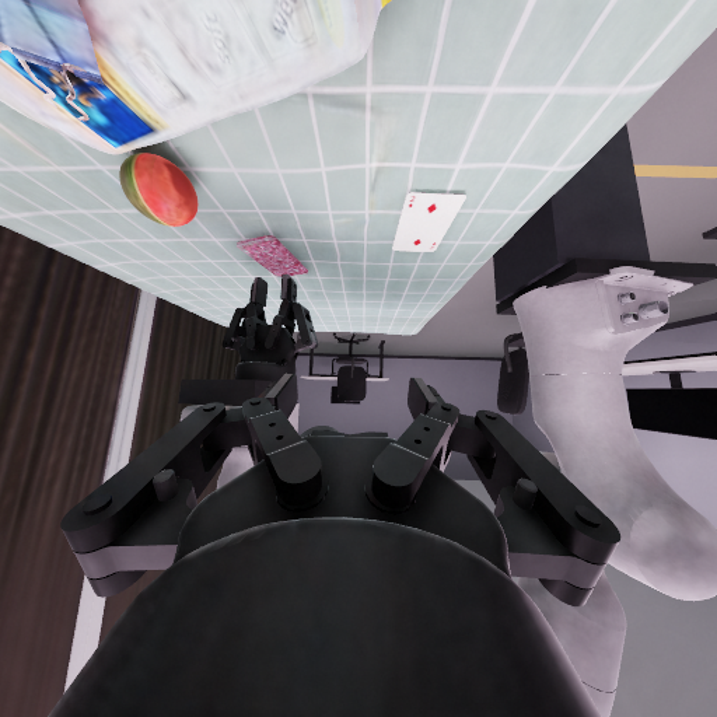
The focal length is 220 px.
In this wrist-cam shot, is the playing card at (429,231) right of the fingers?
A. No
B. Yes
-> B
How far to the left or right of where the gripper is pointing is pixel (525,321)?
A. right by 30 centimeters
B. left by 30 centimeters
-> A
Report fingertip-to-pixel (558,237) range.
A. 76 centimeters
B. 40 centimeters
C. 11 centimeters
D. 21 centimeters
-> B
